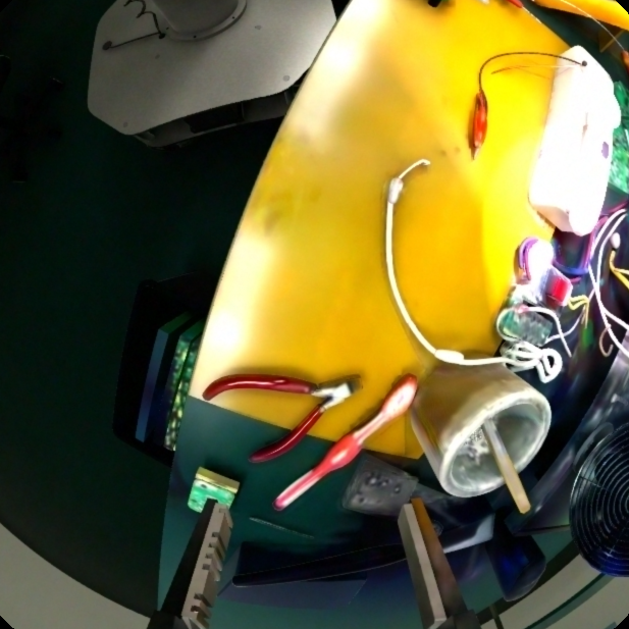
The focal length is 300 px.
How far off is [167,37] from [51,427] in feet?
5.984

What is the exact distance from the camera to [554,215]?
0.179 meters

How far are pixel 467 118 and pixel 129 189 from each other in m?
1.039

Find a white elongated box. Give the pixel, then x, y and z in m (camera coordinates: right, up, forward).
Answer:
(558, 145), at (0.192, 0.133, 0.154)

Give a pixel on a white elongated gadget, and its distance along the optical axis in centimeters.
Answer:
(598, 170), 13.3 centimeters

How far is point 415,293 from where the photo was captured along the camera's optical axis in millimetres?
214

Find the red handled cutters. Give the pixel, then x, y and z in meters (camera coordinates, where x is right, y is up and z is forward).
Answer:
(343, 384), at (0.022, -0.053, 0.223)

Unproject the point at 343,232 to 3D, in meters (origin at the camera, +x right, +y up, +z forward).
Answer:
(0.020, 0.057, 0.203)

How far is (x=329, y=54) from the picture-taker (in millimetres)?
166

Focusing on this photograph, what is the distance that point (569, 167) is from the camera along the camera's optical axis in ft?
0.496

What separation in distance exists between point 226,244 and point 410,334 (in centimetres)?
78.7

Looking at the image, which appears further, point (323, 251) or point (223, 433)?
point (223, 433)

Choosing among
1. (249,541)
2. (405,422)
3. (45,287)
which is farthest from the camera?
(45,287)

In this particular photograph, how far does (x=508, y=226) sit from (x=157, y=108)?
643mm

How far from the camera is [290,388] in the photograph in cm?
21.8

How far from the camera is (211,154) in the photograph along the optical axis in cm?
81.4

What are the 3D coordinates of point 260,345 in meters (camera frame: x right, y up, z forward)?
(-0.041, -0.023, 0.225)

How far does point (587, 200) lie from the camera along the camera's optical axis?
0.141 m

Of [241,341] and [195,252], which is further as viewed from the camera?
[195,252]

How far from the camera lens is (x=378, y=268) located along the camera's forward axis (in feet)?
0.687
